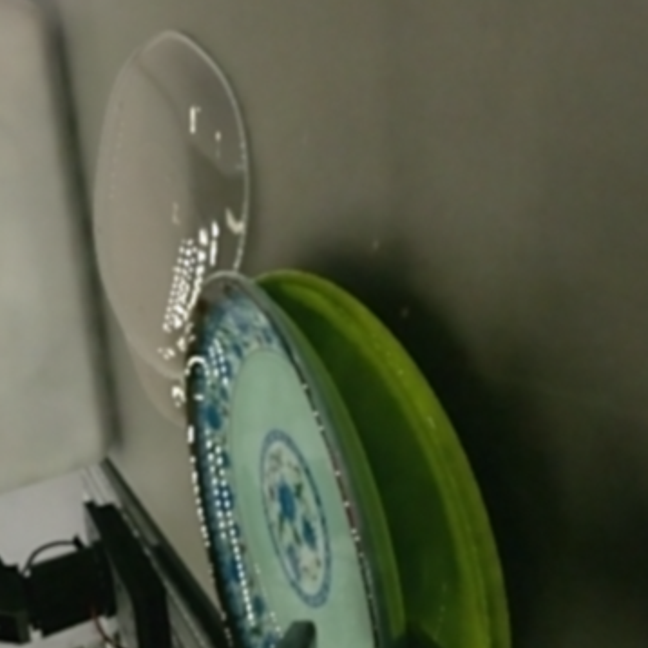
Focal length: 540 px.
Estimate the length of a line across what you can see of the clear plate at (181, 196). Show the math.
Real span ≈ 14.4 cm
Opposite edges: (171, 30), (171, 377)
Apparent span = 377 − 30 = 347 px
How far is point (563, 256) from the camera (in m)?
0.101
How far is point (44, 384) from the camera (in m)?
0.431
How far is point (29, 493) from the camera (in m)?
0.736
